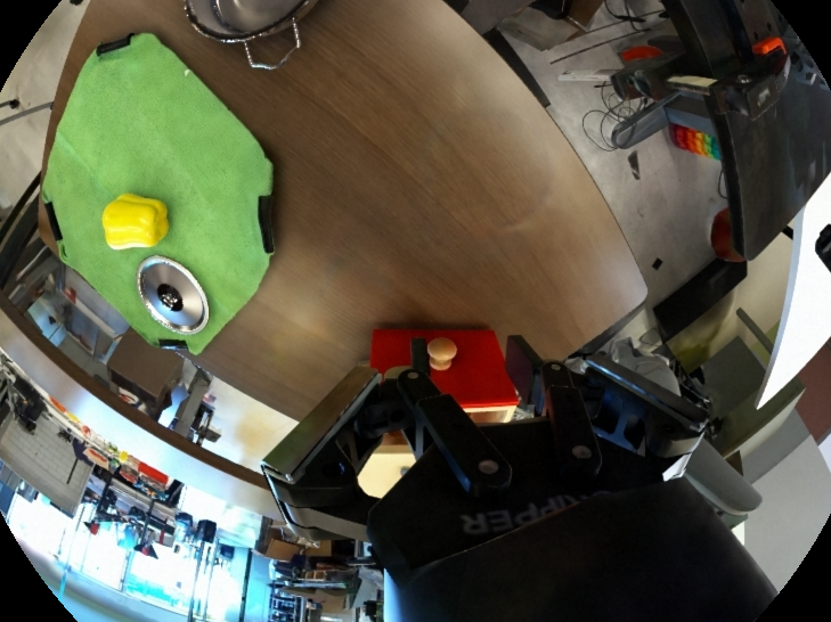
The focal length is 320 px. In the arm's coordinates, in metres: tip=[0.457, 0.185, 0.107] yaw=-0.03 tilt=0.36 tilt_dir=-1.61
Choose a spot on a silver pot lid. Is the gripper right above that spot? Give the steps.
Silver pot lid: pixel (169, 297)
Spot straight below the gripper: (444, 252)
Offset right in the picture ~ -0.268 m
Offset up in the picture ~ -0.027 m
Picture right, in the arm's axes = (cos(yaw), sin(yaw)) = (cos(-0.03), sin(-0.03)) = (1.000, -0.030)
Picture up, in the arm's axes = (-sin(yaw), cos(yaw)) = (0.030, 1.000)
Move = offset right * picture right + offset up * picture up = -0.268 * (1.000, -0.030) + (-0.027) * (0.030, 1.000) = (-0.269, -0.019) m
Target = tip + move = (0.457, 0.185) + (-0.269, -0.019) = (0.188, 0.166) m
Distance to move = sqrt((-0.269)**2 + (-0.019)**2) = 0.270 m
Lined up (within 0.02 m)? 0.270 >= 0.02, so no
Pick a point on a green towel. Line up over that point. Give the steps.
Green towel: pixel (165, 138)
Spot straight below the gripper: (444, 252)
Offset right in the picture ~ -0.223 m
Offset up in the picture ~ 0.119 m
Picture right, in the arm's axes = (cos(yaw), sin(yaw)) = (cos(-0.03), sin(-0.03)) = (1.000, -0.030)
Picture up, in the arm's axes = (-sin(yaw), cos(yaw)) = (0.030, 1.000)
Move = offset right * picture right + offset up * picture up = -0.223 * (1.000, -0.030) + 0.119 * (0.030, 1.000) = (-0.219, 0.126) m
Target = tip + move = (0.457, 0.185) + (-0.219, 0.126) = (0.238, 0.311) m
Distance to move = sqrt((-0.219)**2 + 0.126**2) = 0.253 m
Lined up to begin with (within 0.02 m)? 0.253 >= 0.02, so no
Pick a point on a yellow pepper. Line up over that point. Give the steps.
Yellow pepper: pixel (119, 222)
Spot straight below the gripper: (444, 252)
Offset right in the picture ~ -0.261 m
Offset up in the picture ~ 0.068 m
Picture right, in the arm's axes = (cos(yaw), sin(yaw)) = (cos(-0.03), sin(-0.03)) = (1.000, -0.030)
Picture up, in the arm's axes = (-sin(yaw), cos(yaw)) = (0.030, 1.000)
Move = offset right * picture right + offset up * picture up = -0.261 * (1.000, -0.030) + 0.068 * (0.030, 1.000) = (-0.259, 0.076) m
Target = tip + move = (0.457, 0.185) + (-0.259, 0.076) = (0.198, 0.261) m
Distance to move = sqrt((-0.259)**2 + 0.076**2) = 0.270 m
Lined up to begin with (within 0.02 m)? 0.270 >= 0.02, so no
